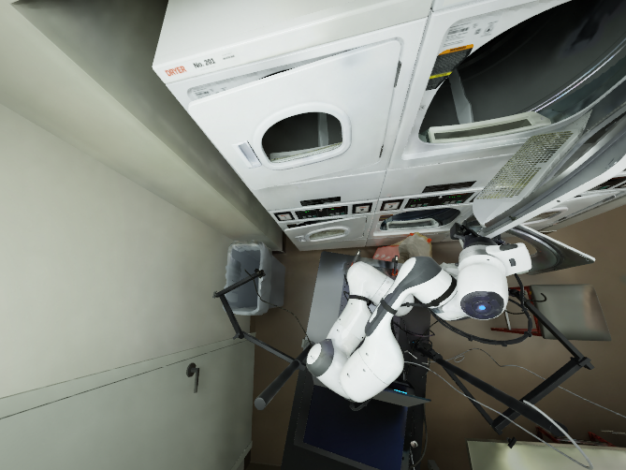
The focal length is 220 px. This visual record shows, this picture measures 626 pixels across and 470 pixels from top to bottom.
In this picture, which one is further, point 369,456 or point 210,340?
point 210,340

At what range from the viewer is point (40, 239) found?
665 mm

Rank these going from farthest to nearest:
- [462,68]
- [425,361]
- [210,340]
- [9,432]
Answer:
[210,340], [462,68], [425,361], [9,432]

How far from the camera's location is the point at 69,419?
66.4 centimetres

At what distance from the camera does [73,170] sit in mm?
785

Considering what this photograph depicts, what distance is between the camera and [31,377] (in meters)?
0.597

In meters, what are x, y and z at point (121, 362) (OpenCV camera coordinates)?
(-0.850, 0.563, 0.867)

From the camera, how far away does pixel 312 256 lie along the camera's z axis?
7.917 feet

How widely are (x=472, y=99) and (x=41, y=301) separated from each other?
1.945 metres

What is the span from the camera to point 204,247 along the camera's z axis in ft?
5.034

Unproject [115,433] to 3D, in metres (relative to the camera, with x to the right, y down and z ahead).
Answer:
(-0.825, 0.826, 0.799)

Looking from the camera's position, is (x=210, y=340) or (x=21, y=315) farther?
(x=210, y=340)

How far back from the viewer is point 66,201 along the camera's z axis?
0.751 m

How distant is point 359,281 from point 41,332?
1082 millimetres

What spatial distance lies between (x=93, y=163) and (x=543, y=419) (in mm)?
1545

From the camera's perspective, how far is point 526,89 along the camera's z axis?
104.5cm

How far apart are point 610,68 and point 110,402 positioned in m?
2.154
